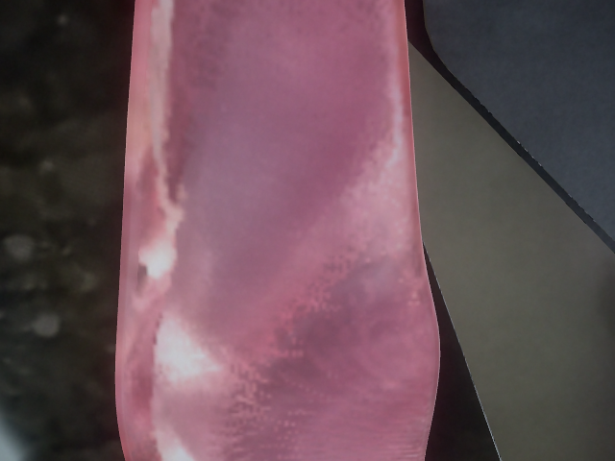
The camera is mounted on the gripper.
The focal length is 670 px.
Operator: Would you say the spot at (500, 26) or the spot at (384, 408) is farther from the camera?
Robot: spot at (500, 26)
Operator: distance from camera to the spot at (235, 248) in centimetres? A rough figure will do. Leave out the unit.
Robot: 15
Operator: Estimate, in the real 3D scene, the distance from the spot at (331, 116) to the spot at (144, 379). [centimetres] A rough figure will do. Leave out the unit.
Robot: 8
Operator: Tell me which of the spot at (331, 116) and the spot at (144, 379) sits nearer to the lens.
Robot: spot at (331, 116)
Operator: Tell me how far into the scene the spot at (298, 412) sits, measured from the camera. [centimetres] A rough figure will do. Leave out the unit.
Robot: 17
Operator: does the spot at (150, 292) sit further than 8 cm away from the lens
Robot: yes
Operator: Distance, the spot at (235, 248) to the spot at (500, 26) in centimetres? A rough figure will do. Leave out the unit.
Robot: 44
